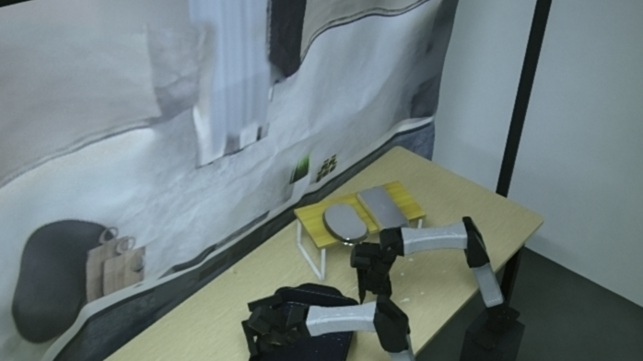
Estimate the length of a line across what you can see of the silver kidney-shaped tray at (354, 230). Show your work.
True span ≈ 12.2 cm
Edge pixels: (330, 235), (358, 214)
Span in pixels = √((358 − 330)² + (235 − 214)²) = 35 px
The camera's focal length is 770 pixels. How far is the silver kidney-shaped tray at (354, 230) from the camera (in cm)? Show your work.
Distance from the camera = focal length × true span / span in pixels = 770 × 12.2 / 35 = 268.4 cm
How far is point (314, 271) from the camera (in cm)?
263.3
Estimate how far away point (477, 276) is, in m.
2.280
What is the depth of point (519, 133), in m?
3.482
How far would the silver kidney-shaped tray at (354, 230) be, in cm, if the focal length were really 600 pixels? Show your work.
Distance from the camera = focal length × true span / span in pixels = 600 × 12.2 / 35 = 209.1 cm
